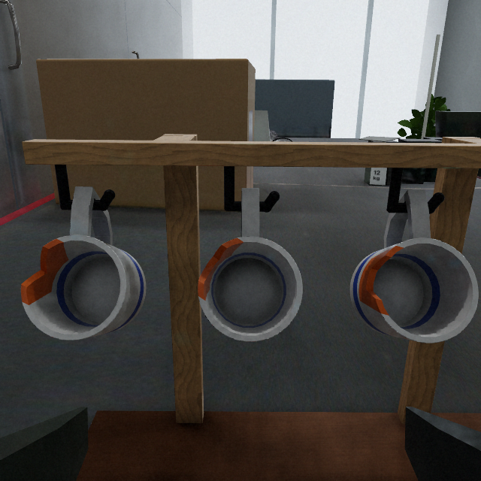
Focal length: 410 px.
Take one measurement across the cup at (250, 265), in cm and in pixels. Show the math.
Physical size ≈ 5.2 cm
Edges: (217, 249), (302, 290)
Size in pixels = √((302 - 217)² + (290 - 249)²) = 94 px
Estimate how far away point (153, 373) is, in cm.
41.8
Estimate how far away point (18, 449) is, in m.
0.069
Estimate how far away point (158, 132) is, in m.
0.976
